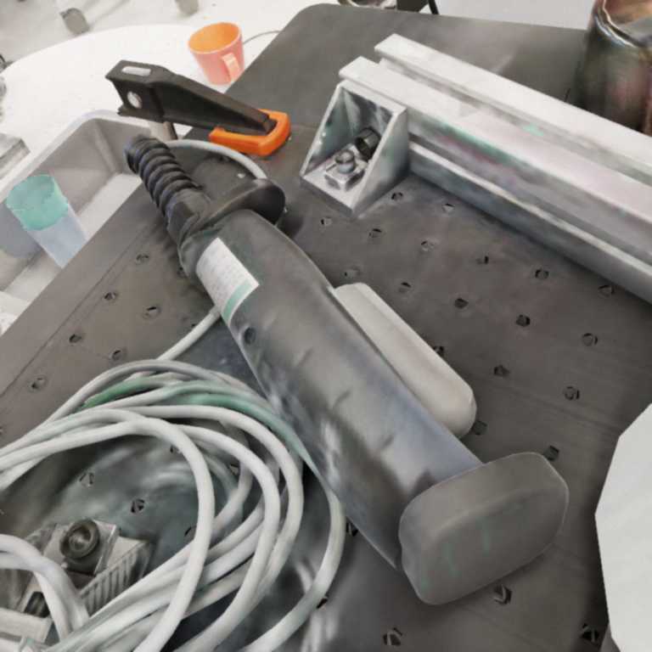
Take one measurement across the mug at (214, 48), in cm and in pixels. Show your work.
Physical size ~ 6.5 cm
Endpoints: (212, 23), (219, 84)
Apparent size = sqrt((219 - 212)**2 + (84 - 23)**2) = 61 px
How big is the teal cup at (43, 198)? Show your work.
Physical size ~ 4.5 cm
Endpoints: (14, 214), (60, 190)
Apparent size = sqrt((60 - 14)**2 + (214 - 190)**2) = 52 px
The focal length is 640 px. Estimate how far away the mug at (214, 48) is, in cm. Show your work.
Depth = focal length * physical size / apparent size = 640 * 6.5 / 61 = 68.2 cm
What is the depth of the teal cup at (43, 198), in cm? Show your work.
Depth = focal length * physical size / apparent size = 640 * 4.5 / 52 = 55.4 cm
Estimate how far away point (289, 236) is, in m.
0.30
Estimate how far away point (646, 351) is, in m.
0.23
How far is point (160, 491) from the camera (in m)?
0.23
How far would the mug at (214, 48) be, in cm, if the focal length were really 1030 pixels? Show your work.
Depth = focal length * physical size / apparent size = 1030 * 6.5 / 61 = 109.8 cm
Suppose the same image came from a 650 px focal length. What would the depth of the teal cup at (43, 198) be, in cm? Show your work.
Depth = focal length * physical size / apparent size = 650 * 4.5 / 52 = 56.2 cm
